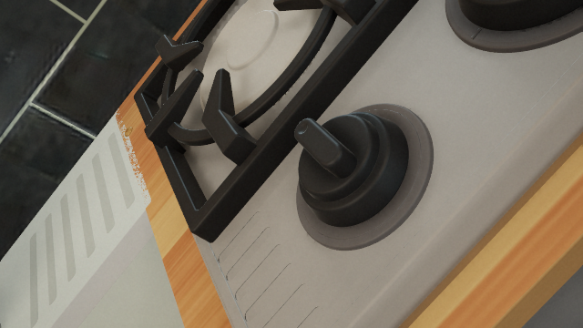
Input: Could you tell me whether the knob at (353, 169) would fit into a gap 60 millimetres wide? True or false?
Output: True
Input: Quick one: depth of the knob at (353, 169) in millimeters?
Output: ~137 millimetres
